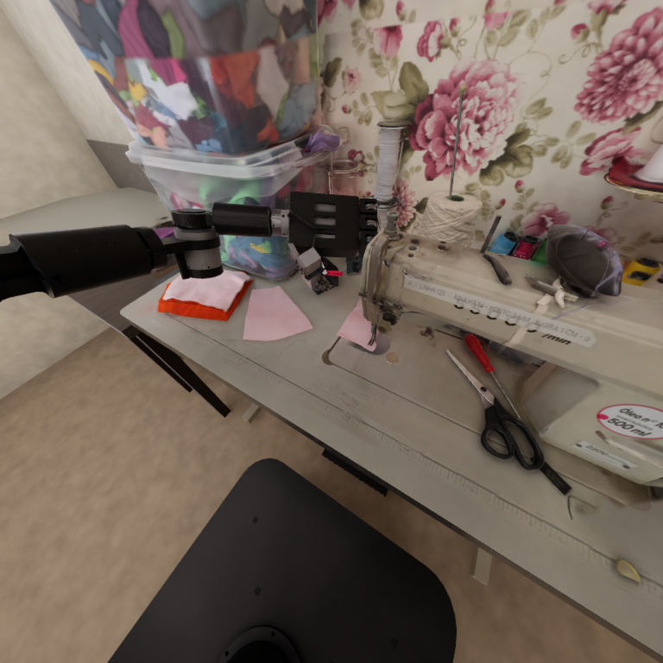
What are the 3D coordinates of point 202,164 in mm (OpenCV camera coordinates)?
(-246, -319, 456)

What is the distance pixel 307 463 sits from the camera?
3.349ft

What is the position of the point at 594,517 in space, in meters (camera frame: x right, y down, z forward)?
(0.329, 0.233, 0.299)

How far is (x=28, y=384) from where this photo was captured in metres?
1.35

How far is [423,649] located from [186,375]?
938 millimetres

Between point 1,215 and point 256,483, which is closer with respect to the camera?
point 256,483

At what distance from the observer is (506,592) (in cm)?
75.4

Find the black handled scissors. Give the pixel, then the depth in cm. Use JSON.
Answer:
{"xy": [492, 411], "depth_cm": 38.0}

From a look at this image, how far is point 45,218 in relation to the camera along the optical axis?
1074 mm

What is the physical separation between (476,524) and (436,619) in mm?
378

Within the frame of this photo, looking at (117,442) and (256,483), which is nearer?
(256,483)

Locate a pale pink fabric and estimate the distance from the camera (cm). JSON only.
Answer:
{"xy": [265, 315], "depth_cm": 55.8}

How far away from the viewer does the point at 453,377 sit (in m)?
0.43

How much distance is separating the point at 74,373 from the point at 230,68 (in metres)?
1.81

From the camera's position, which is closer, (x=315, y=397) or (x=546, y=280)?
(x=546, y=280)

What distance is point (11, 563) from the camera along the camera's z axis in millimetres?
863

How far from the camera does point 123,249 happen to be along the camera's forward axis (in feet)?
1.02

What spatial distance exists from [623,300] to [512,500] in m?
0.27

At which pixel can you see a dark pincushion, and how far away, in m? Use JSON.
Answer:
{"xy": [590, 255], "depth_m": 0.225}

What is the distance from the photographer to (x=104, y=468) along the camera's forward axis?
3.447ft
